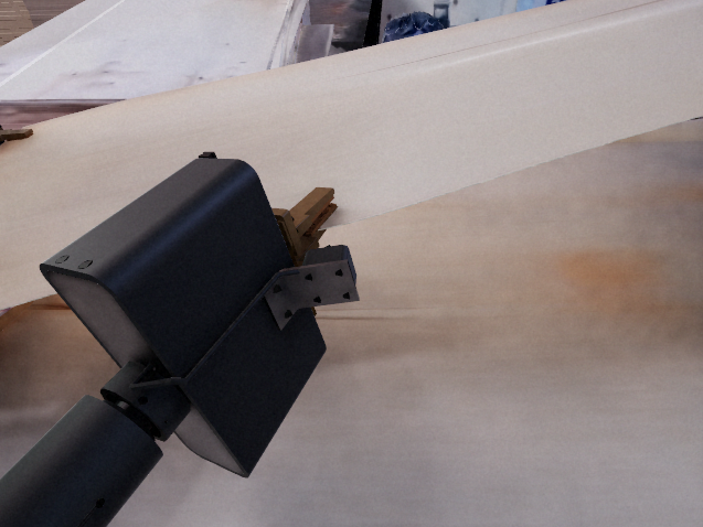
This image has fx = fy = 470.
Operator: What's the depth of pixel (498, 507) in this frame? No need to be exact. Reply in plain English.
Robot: From the look of it, pixel (498, 507) is 11 inches from the camera.
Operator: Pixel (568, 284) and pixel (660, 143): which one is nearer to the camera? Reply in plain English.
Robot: Between pixel (568, 284) and pixel (660, 143), the one that comes first in depth is pixel (568, 284).
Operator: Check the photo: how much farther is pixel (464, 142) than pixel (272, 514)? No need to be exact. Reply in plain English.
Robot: The distance from the camera to pixel (464, 142) exceeds that to pixel (272, 514) by 2 inches.
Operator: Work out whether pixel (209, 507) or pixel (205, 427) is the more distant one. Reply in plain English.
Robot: Of pixel (209, 507) and pixel (205, 427), the more remote from the camera is pixel (209, 507).
